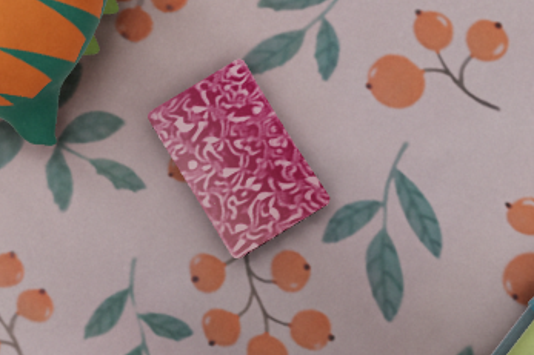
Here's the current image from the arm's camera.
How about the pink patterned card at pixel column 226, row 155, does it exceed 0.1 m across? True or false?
False.
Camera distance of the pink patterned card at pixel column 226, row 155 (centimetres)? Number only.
27.6
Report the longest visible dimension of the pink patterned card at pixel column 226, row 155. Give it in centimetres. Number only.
8.6
